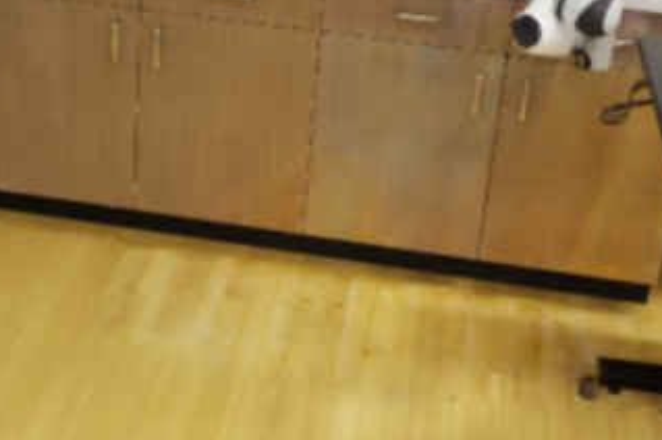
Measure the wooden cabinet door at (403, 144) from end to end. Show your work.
Actual size ≈ 43.0 cm
Edge pixels: (311, 131), (491, 157)
Apparent size = √((491 - 311)² + (157 - 131)²) = 182 px
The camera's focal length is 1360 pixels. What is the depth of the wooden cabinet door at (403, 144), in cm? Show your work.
Distance = focal length · actual size / apparent size = 1360 · 43.0 / 182 = 321.3 cm
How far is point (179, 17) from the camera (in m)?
3.204
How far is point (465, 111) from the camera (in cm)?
317.8
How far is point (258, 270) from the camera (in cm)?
341.9
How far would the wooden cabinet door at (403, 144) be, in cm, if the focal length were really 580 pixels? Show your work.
Distance = focal length · actual size / apparent size = 580 · 43.0 / 182 = 137.0 cm
